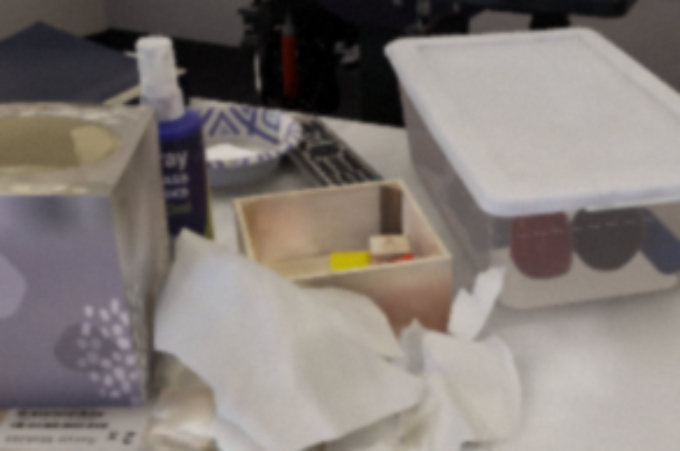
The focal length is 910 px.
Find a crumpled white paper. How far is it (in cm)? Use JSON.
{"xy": [436, 433], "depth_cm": 51.4}
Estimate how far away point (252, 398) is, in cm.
45.7
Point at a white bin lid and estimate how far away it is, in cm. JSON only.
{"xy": [555, 122], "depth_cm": 68.2}
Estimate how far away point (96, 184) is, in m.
0.430
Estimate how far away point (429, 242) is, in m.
0.644
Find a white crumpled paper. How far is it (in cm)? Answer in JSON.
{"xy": [287, 347], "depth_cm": 47.6}
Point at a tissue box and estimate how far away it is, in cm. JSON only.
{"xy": [54, 298], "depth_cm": 44.8}
